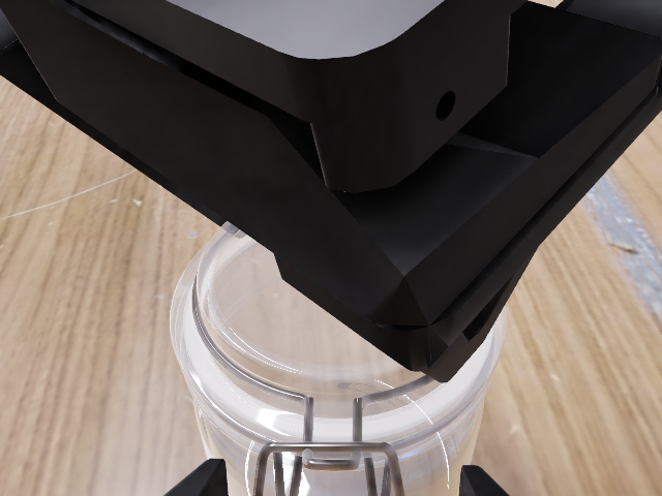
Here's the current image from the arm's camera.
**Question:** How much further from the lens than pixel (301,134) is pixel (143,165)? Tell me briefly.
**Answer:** Pixel (143,165) is farther by 7.9 centimeters.

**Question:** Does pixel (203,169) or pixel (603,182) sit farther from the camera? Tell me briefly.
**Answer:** The more distant is pixel (603,182).

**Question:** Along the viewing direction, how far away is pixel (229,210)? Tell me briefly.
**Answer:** The depth is 7.2 centimeters.

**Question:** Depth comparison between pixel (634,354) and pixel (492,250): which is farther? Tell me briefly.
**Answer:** Looks like pixel (634,354).

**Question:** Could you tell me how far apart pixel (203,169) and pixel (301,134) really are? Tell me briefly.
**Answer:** Approximately 1.7 centimeters.

